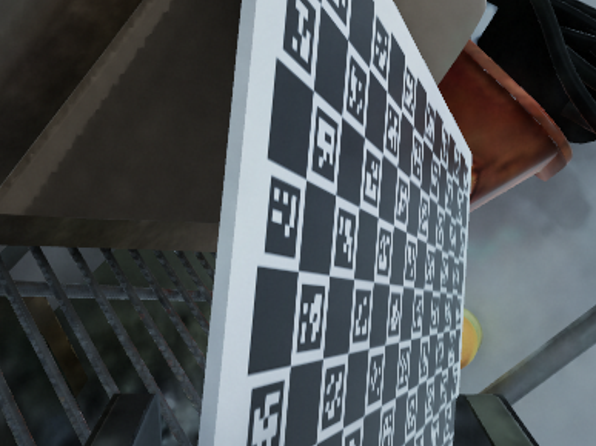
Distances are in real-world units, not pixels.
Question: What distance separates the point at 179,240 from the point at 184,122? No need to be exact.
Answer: Roughly 0.15 m

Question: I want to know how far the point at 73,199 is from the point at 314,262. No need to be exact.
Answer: Roughly 0.06 m

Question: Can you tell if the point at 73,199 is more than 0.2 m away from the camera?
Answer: No

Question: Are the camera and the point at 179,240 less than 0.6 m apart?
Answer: Yes

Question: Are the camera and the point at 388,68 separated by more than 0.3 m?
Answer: No

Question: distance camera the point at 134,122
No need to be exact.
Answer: Roughly 0.13 m

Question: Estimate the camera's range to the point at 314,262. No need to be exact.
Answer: Roughly 0.14 m

